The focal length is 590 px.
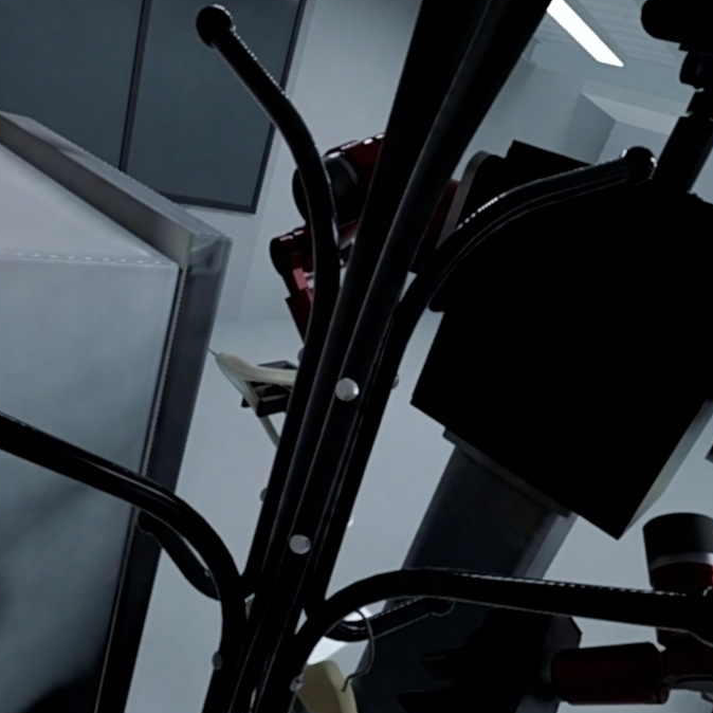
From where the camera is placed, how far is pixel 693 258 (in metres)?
0.52

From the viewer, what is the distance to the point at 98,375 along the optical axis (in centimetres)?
52.6

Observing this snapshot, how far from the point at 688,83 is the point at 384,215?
48.1 cm

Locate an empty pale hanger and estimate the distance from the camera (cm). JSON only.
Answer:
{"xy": [237, 365], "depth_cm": 77.7}

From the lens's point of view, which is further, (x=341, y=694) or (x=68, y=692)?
(x=68, y=692)

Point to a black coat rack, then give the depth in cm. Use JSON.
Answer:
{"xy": [453, 103], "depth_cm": 19.2}

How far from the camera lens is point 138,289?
0.52 metres

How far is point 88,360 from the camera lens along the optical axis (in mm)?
512

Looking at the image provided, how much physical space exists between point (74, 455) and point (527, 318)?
18.76 inches

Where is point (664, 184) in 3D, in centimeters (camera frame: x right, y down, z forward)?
(30.1, -16.6, 58.1)

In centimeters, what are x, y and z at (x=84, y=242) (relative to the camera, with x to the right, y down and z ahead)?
(-22.7, -9.4, 51.0)

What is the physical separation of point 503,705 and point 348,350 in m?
0.35

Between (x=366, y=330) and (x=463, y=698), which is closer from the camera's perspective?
(x=366, y=330)

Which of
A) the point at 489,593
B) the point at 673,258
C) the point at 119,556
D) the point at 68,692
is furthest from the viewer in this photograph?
the point at 68,692

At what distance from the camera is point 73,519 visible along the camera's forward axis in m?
0.58

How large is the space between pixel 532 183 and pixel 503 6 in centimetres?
19.4

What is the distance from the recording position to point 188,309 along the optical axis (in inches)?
22.21

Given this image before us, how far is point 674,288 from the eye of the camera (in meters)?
0.53

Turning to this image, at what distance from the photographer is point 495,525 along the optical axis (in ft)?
2.22
